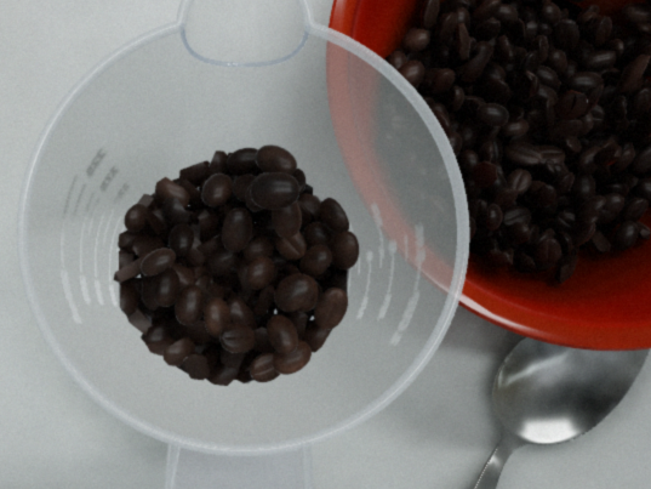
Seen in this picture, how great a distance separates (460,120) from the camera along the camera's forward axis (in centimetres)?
23.8

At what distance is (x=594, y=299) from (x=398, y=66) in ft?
0.34

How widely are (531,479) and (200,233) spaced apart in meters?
0.16

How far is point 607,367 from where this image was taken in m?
0.23

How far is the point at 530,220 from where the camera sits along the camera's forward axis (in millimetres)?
236

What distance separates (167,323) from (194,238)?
0.03 metres

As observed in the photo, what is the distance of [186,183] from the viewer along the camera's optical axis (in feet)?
0.56

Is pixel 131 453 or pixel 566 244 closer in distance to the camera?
pixel 131 453

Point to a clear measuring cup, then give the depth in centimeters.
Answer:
(239, 252), 17.2 centimeters

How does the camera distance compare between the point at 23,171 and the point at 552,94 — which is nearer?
the point at 23,171

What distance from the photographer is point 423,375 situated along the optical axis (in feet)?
0.75

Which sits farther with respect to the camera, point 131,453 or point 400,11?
point 400,11

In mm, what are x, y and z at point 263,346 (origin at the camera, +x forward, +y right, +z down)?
(165, -18, 29)

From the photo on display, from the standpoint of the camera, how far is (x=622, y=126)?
0.24 m

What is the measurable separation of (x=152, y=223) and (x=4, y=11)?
0.402 ft

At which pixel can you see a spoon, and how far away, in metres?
(525, 409), 0.232 metres

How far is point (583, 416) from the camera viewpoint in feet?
0.76

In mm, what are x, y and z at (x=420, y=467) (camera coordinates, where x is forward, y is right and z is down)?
(223, 34, 84)

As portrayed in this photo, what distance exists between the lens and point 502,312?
0.18 meters
